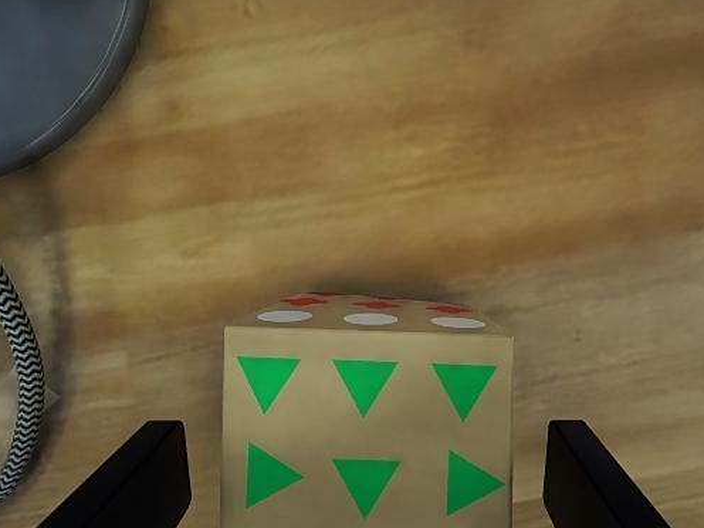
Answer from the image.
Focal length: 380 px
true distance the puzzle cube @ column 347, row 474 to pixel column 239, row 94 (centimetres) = 12
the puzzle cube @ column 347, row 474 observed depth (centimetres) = 7
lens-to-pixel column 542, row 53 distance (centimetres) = 12
